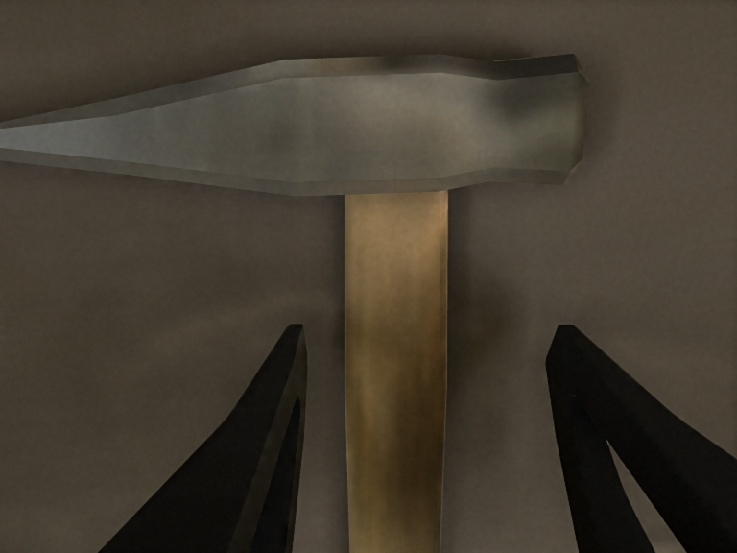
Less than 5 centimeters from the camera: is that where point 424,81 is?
No.
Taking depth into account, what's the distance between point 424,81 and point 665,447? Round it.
They're about 7 centimeters apart.
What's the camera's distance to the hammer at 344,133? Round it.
Depth: 10 centimeters.
